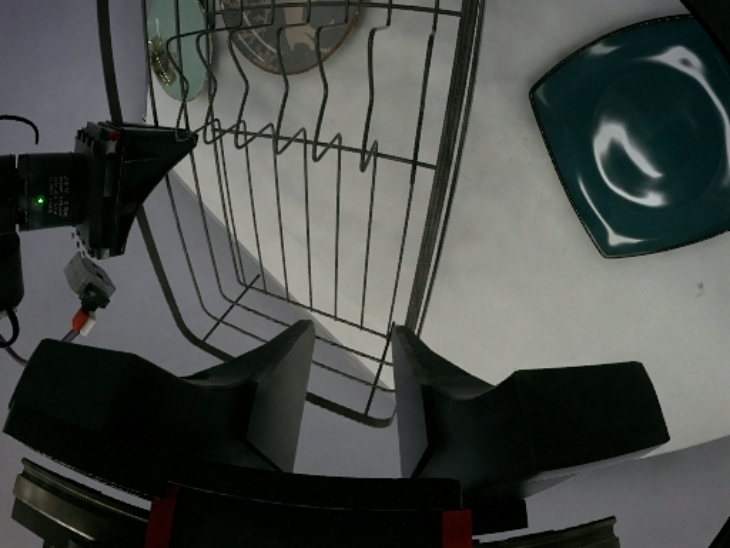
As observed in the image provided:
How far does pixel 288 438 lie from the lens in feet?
0.35

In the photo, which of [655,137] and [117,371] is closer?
[117,371]

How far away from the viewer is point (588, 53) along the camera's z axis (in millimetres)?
196

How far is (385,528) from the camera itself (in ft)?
0.09

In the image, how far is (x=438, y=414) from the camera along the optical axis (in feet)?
0.24

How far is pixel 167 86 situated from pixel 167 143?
0.36m

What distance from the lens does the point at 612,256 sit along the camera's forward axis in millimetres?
273

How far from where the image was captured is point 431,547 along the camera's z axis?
0.03 metres

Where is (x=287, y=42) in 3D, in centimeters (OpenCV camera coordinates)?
(-8.8, -26.3, 34.0)

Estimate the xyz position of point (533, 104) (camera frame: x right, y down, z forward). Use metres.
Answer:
(0.135, -0.135, 0.241)

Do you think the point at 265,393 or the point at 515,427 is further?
the point at 265,393

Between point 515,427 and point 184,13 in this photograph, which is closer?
point 515,427

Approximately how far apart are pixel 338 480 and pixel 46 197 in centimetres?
26.4

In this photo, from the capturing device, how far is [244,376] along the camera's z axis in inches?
3.16

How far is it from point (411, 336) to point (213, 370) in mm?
72

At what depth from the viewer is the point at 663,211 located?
0.761 feet

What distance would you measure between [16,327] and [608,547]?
1.026 feet
